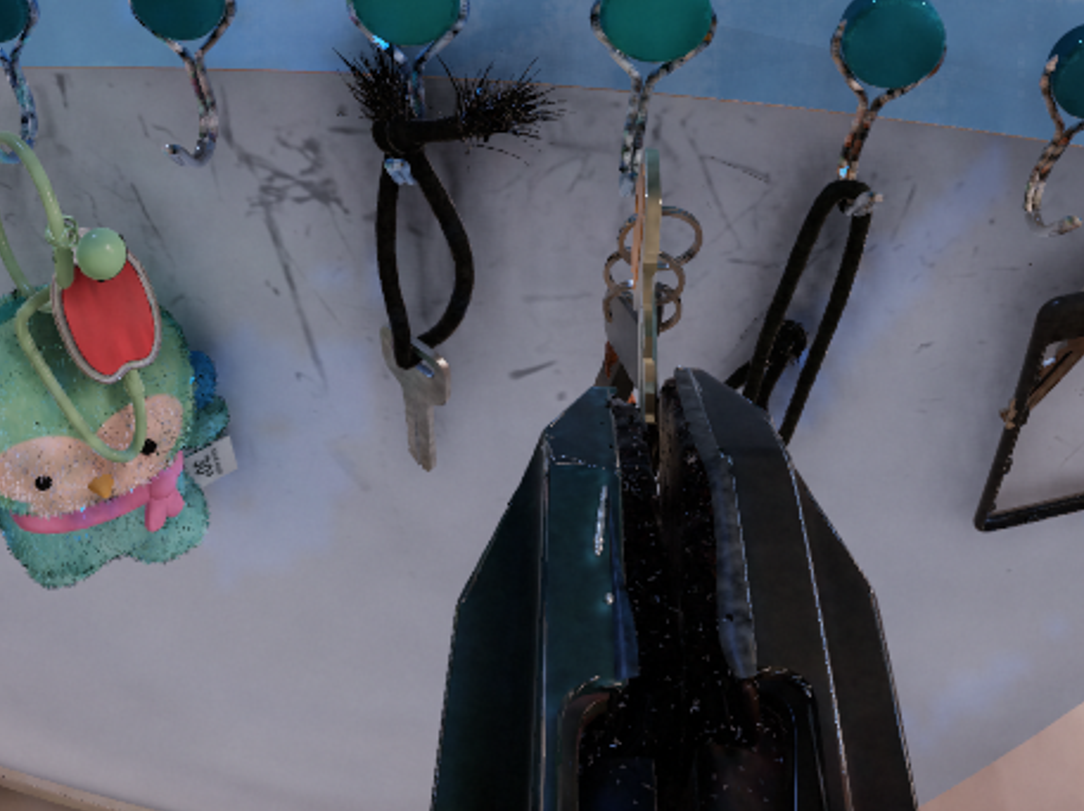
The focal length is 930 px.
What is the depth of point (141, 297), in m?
0.197
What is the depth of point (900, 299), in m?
0.209
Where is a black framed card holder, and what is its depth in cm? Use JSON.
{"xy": [1061, 423], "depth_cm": 22.3}
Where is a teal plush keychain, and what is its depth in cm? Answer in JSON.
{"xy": [15, 430], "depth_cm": 19.3}
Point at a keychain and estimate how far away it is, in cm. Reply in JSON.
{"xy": [625, 311], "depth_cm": 14.9}
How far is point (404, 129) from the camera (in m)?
0.170
